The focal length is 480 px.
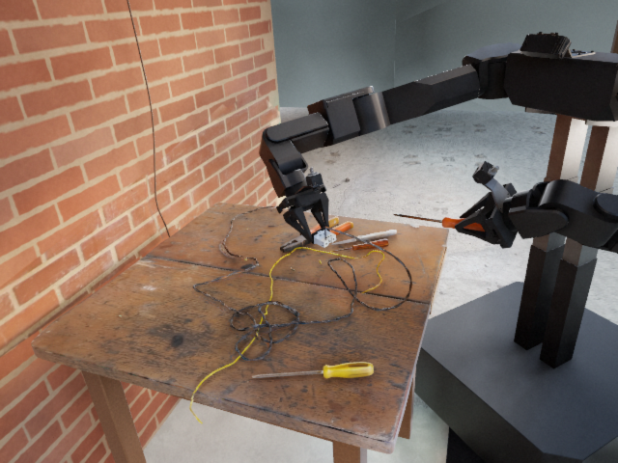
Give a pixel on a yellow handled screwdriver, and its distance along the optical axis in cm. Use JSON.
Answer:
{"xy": [360, 372], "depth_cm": 77.0}

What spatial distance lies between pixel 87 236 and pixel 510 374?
4.033 feet

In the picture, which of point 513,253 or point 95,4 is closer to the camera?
point 95,4

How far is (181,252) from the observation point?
120.2cm

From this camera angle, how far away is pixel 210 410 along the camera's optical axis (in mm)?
1656

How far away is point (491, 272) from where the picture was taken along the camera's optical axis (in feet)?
7.720

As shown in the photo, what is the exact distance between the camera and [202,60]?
1.626 meters

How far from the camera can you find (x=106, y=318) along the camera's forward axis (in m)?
0.969

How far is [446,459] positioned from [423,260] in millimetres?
715

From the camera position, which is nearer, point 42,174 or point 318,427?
point 318,427

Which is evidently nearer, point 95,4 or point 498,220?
point 498,220

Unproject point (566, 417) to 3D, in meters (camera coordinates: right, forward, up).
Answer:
(0.671, 1.238, -0.485)

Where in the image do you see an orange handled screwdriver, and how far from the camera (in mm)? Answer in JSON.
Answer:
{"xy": [447, 223], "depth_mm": 880}

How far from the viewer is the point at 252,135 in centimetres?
205.3

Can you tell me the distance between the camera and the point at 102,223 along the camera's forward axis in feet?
4.113

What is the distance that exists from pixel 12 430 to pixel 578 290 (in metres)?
1.432

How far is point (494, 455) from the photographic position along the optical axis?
51.91 inches

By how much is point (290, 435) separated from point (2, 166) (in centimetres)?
113.2

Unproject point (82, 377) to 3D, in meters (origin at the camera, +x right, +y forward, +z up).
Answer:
(-0.590, 1.238, -0.381)

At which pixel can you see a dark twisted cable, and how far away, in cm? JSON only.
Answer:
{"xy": [254, 326], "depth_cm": 88.7}
